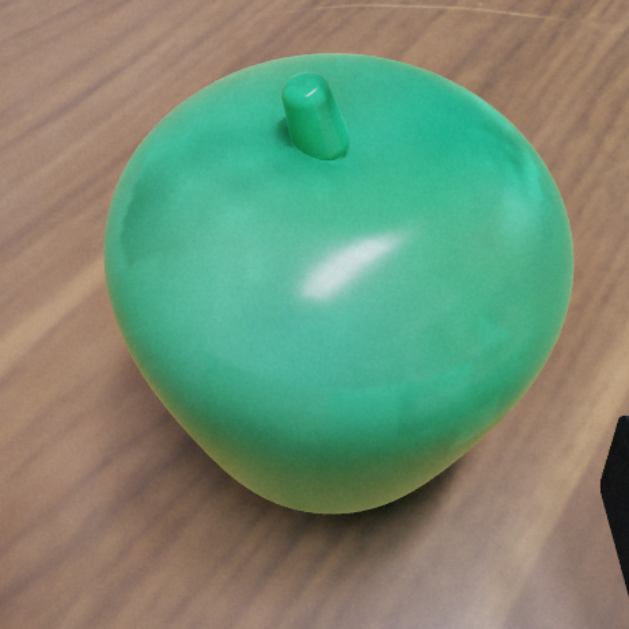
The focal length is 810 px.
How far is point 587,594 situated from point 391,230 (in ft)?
0.285

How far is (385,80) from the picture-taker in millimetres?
114

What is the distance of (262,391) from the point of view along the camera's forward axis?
0.098 meters

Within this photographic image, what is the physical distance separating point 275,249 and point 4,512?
0.089 metres

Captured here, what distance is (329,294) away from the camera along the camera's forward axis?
0.094m

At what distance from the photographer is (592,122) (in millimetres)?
216

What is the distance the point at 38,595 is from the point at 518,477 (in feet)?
0.294

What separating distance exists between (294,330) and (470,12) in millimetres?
183

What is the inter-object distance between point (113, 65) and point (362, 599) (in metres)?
0.158

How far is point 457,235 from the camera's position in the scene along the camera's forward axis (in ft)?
0.322

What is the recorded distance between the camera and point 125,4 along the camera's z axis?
9.53 inches

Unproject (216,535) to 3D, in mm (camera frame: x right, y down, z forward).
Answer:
(-18, 40, 152)

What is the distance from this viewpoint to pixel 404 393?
9.7 cm

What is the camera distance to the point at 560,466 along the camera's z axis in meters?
0.161

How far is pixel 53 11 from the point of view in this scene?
0.239 metres

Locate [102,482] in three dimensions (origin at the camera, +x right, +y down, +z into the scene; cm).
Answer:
(-4.0, 3.1, 15.7)

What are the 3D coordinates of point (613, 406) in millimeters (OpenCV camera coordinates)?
(61, 18, 168)
